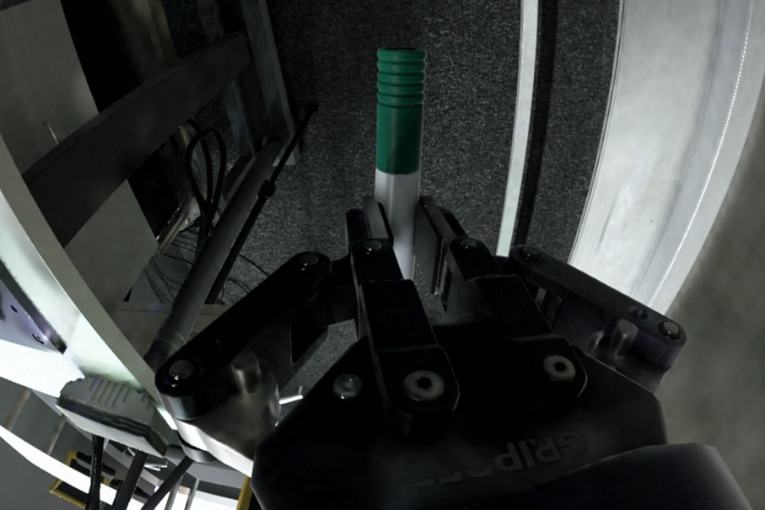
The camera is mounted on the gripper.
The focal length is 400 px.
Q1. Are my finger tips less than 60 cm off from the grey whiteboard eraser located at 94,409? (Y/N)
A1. Y

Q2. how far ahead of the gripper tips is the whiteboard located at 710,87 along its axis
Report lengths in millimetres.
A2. 23 mm

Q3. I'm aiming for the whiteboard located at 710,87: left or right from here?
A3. Right

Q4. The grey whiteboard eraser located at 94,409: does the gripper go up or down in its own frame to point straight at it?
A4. Down

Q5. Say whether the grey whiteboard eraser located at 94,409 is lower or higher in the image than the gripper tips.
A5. Lower

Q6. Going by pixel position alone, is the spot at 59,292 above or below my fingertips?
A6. Below

